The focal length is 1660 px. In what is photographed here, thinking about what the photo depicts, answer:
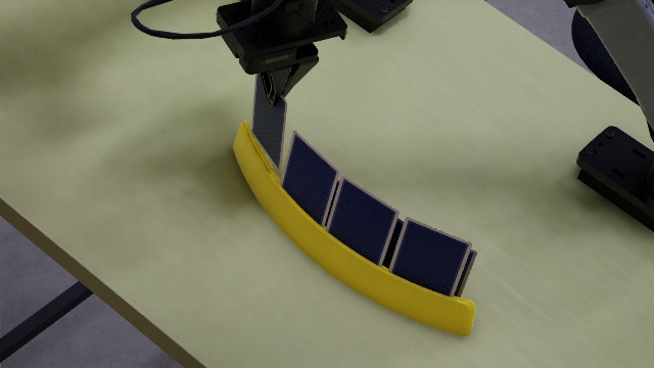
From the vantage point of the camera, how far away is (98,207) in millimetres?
1581

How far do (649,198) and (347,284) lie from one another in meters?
0.328

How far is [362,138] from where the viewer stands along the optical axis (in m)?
1.702

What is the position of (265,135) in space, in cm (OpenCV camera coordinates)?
(-5.9, -4.6, 158.1)

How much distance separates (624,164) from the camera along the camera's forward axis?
1.702 m

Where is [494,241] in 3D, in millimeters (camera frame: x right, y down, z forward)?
(165, 57, 1639)

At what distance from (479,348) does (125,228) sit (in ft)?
1.152

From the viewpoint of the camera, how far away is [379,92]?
68.99 inches

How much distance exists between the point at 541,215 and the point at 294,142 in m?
0.290

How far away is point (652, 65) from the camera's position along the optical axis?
151.1cm

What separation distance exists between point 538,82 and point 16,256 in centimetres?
97.5

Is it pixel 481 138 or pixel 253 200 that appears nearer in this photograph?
pixel 253 200

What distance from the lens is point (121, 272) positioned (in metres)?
1.533

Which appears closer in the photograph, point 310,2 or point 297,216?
point 310,2

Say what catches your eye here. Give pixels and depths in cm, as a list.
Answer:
- yellow card rack [323,247]: 156.1 cm

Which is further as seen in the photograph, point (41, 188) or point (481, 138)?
point (481, 138)

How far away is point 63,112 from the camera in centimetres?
165.4

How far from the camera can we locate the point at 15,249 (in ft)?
8.099
